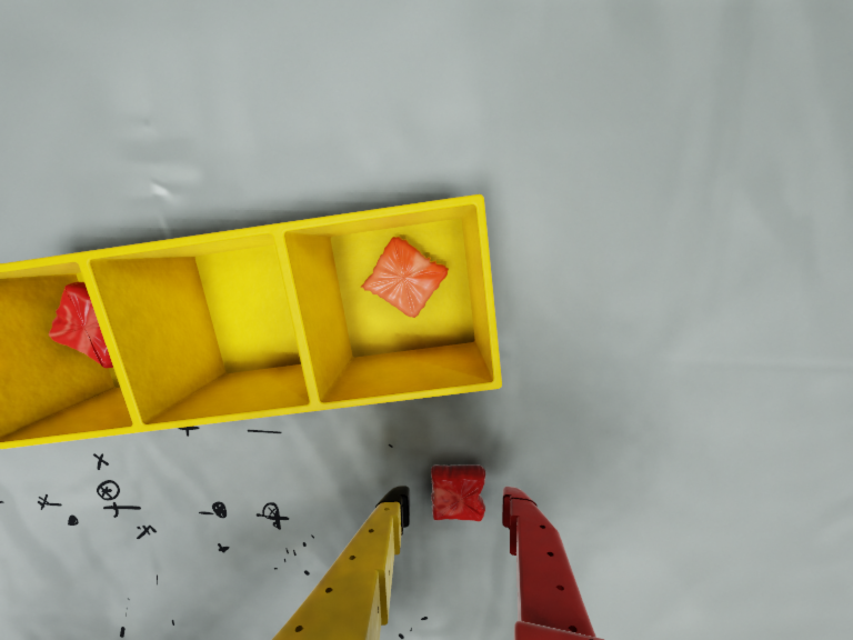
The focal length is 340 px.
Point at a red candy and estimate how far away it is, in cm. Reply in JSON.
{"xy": [452, 480], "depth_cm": 13.0}
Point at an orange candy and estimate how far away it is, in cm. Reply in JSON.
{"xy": [409, 288], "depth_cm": 11.2}
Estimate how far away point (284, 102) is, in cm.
11.2
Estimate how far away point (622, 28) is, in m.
0.106
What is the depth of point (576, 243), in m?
0.120
